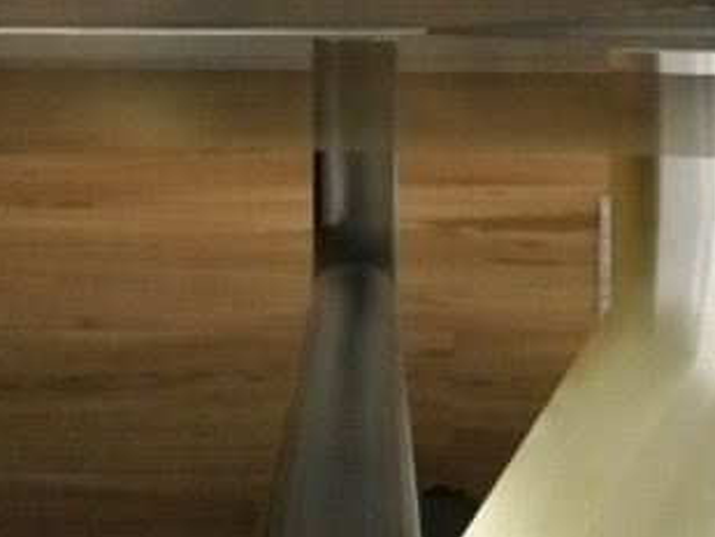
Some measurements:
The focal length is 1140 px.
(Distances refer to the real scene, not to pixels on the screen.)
Now find how far the spot at [226, 333] is from the spot at [133, 303]. 0.101 meters
Depth reading at the spot at [22, 170]? 1.166 meters
Judging from the image, how far is the spot at [437, 324] from the spot at [22, 170]? 0.455 meters
How far into the scene is the spot at [133, 303], counting from the camera? 1.194 meters
Distance of the spot at [226, 333] from the lens? 1.199 meters
What is the distance between the camera and the spot at [179, 507]? 1.238 meters
Find the distance between the spot at [437, 324] and the camera. 1.195 meters
Please tell me the depth of the spot at [186, 310] as seen from the camera. 1.194 meters
